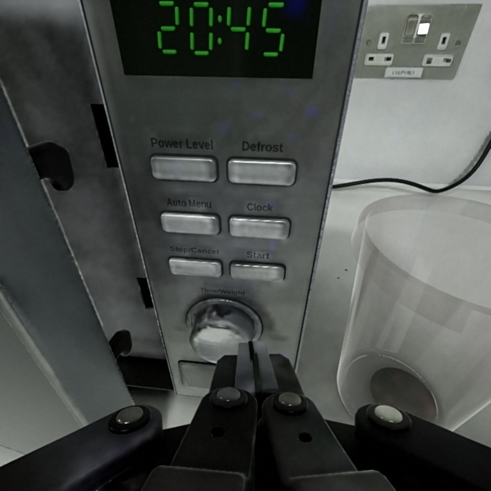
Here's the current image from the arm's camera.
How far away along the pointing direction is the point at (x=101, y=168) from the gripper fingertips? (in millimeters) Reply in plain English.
The forward offset of the point at (x=101, y=168) from the gripper's fingertips along the approach axis is 24 millimeters.
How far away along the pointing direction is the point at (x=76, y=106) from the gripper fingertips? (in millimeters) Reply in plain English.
The forward offset of the point at (x=76, y=106) from the gripper's fingertips along the approach axis is 11 millimeters.
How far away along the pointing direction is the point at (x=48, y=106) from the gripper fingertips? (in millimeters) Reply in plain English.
The forward offset of the point at (x=48, y=106) from the gripper's fingertips along the approach axis is 12 millimeters.
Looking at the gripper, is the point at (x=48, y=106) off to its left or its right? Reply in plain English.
The point at (x=48, y=106) lies to the gripper's left.
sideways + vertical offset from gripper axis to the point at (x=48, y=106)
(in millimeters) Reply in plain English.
The in-plane displacement from the gripper axis to the point at (x=48, y=106) amounts to 82 millimeters left and 101 millimeters up.
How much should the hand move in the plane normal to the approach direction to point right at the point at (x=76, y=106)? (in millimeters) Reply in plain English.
The sideways and vertical offset from the gripper's axis to the point at (x=76, y=106) is 70 millimeters left and 100 millimeters up.
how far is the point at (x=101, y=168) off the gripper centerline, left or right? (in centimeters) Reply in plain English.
The side-to-side move that centers the gripper on the point at (x=101, y=168) is 6.7 centimeters left.
